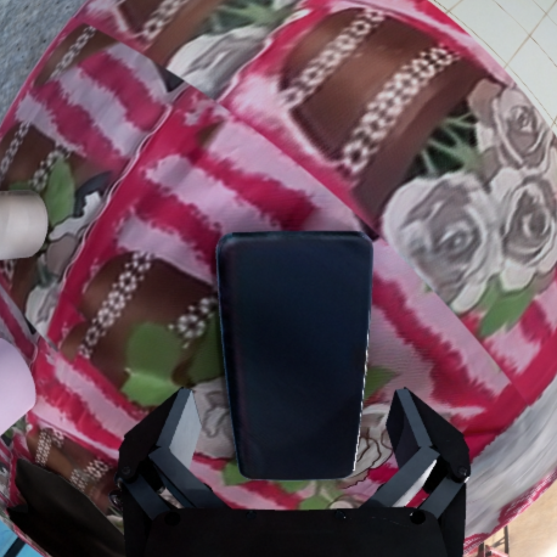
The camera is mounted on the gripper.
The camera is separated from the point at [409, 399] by 0.122 m.
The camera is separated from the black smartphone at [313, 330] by 0.150 m.
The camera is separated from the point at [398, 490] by 0.079 m.
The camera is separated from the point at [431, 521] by 0.056 m.
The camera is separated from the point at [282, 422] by 0.161 m.
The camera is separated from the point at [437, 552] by 0.046 m.
